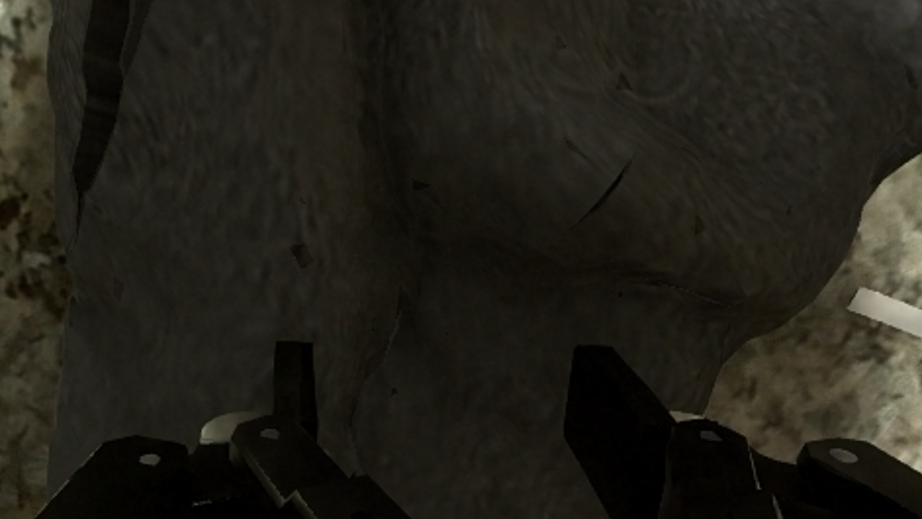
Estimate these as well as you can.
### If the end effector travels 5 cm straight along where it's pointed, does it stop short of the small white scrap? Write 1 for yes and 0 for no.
1

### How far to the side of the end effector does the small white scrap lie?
16.0 cm to the right to line up with the small white scrap.

